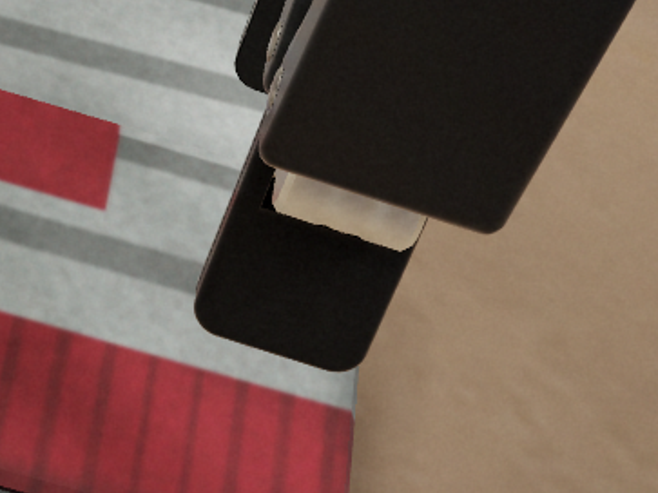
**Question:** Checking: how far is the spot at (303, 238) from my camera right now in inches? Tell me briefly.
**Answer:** Roughly 13.8 inches from the viewpoint.

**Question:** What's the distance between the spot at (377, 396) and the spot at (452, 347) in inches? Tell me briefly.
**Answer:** 0.8 inches

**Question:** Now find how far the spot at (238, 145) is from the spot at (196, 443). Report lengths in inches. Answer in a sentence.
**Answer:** I'd say 2.9 inches.

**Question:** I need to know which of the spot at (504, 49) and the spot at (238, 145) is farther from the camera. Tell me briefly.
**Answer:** Probably the spot at (238, 145).

